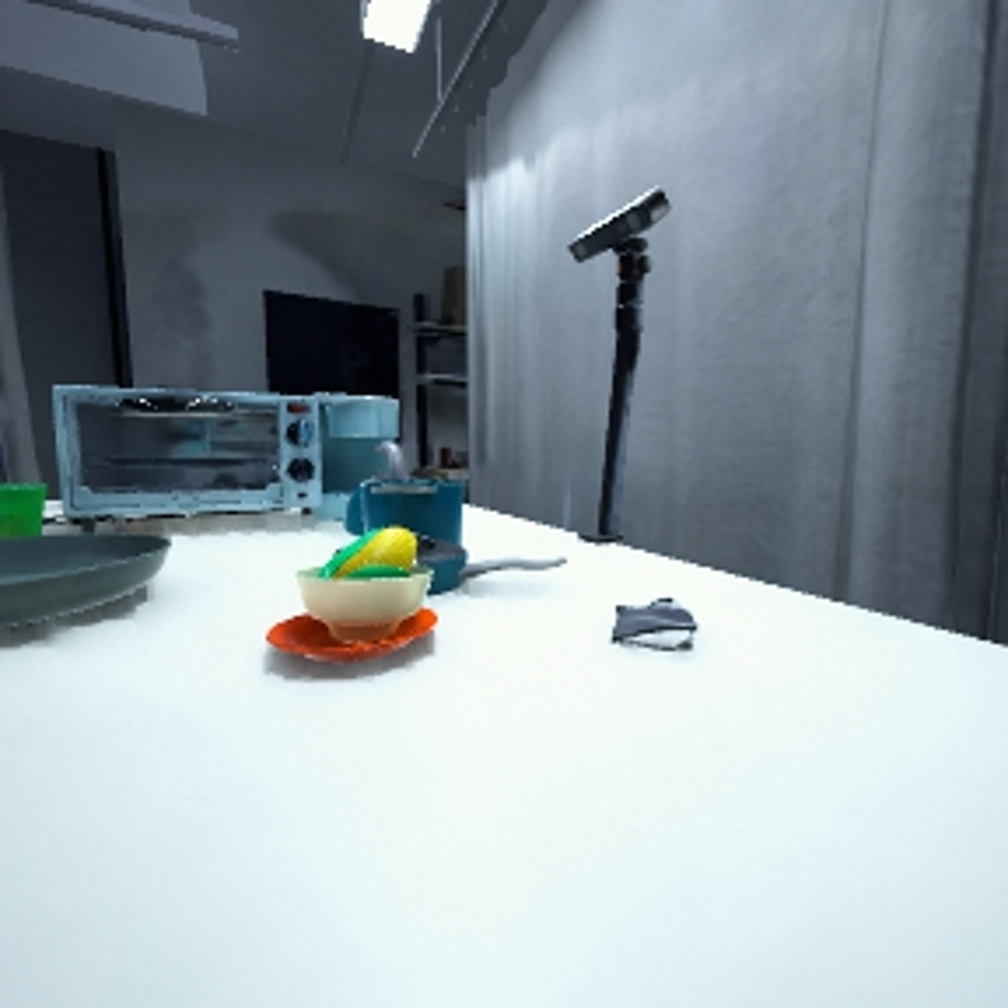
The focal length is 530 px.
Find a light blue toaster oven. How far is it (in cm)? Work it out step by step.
Position in the image: (313, 460)
Endpoints: (225, 392), (225, 510)
Size in the image = 510 − 392 = 118 px
Real size ≈ 17.3 cm
Distance from the camera = focal length × real size ÷ size in the image = 530 × 17.3 ÷ 118 = 77.7 cm
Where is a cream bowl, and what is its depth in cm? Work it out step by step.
Position in the image: (351, 614)
Endpoints: (305, 606), (423, 602)
Size in the image = √((423 − 305)² + (606 − 602)²) = 118 px
Real size ≈ 6.5 cm
Distance from the camera = focal length × real size ÷ size in the image = 530 × 6.5 ÷ 118 = 29.2 cm
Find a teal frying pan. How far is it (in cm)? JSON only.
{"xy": [453, 572], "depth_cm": 44.3}
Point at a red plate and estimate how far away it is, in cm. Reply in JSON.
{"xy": [309, 635], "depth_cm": 32.9}
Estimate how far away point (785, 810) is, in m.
0.17
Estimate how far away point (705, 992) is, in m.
0.12
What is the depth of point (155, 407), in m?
0.72
